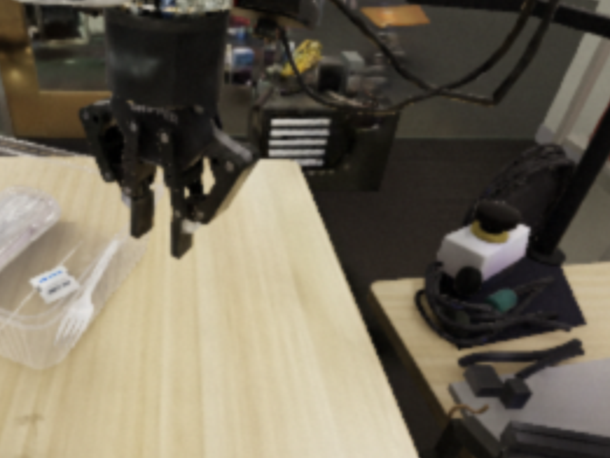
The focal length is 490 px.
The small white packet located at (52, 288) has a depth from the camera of 46.6 cm.
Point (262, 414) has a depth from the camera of 41.3 cm.
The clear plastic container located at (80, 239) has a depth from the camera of 54.2 cm.
